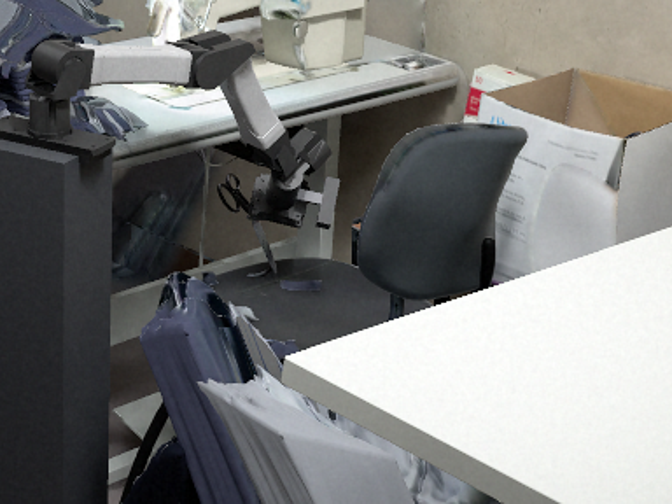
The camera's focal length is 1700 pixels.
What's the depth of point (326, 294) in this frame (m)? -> 3.15 m
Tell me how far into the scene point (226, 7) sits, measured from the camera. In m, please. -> 3.19 m
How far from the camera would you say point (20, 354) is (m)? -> 2.68 m
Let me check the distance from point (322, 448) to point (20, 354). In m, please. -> 0.52 m
